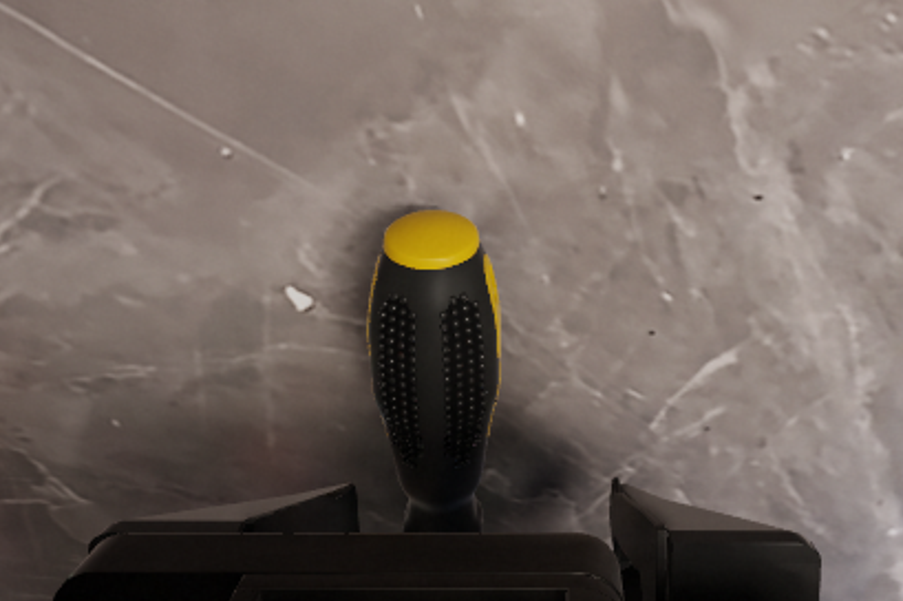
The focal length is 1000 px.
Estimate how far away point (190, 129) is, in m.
0.192
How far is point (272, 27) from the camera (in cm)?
18.4
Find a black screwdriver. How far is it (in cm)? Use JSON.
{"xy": [431, 427], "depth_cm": 19.1}
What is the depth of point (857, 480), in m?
0.232
